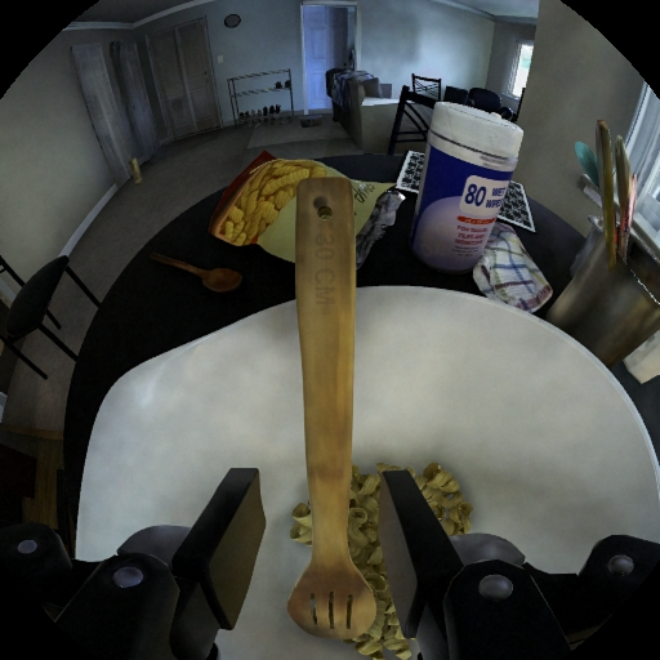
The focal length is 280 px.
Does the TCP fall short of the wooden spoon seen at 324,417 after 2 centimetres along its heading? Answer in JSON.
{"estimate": true}
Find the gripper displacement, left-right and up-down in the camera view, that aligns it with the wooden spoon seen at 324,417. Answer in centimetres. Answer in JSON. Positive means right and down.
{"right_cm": 0.0, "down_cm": -0.9}
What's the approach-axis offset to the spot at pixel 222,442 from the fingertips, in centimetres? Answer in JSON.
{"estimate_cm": 7.6}
